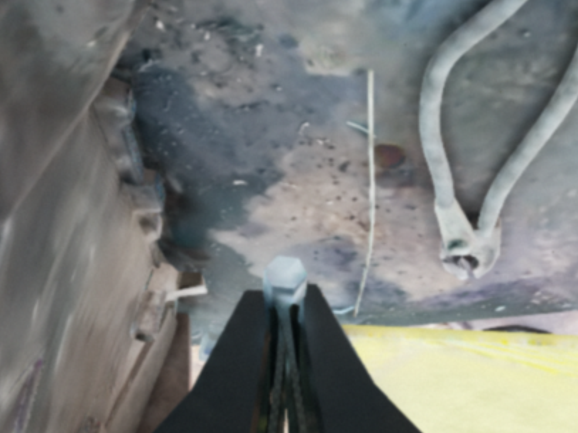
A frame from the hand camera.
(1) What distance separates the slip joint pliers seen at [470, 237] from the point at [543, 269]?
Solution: 0.071 metres.
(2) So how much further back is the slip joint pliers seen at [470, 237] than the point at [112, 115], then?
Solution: 0.060 metres.
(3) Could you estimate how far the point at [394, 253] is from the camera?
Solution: 0.451 metres.
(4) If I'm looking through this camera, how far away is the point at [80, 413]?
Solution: 0.396 metres.
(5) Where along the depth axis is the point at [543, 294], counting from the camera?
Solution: 0.475 metres.
